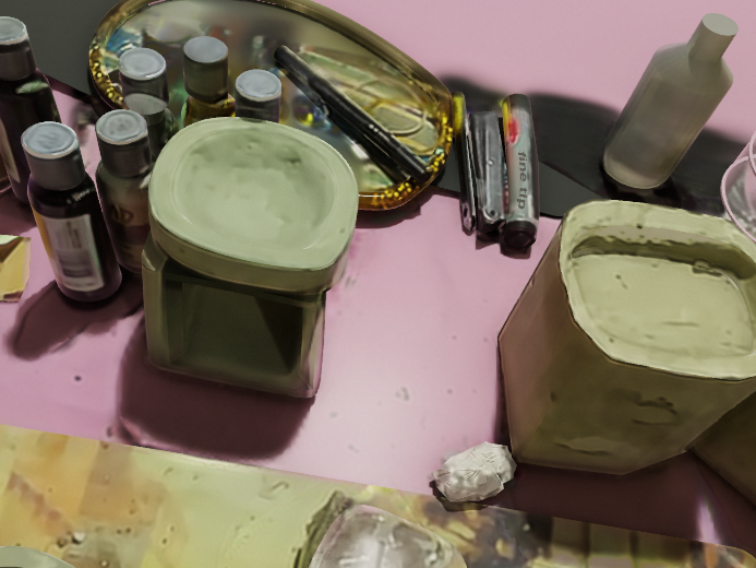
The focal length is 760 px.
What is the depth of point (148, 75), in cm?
32.2
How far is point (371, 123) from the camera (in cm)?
42.3
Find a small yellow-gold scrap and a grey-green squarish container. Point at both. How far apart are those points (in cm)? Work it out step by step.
Small yellow-gold scrap: at (1, 271), depth ≈ 37.5 cm
Grey-green squarish container: at (248, 311), depth ≈ 36.5 cm
Offset across the image ≈ 12.4 cm
Depth offset = 37.5 - 36.5 = 1.0 cm
Total distance = sqrt(offset across the image^2 + depth offset^2) = sqrt(12.4^2 + 1.0^2) = 12.4 cm
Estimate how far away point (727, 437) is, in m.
0.332
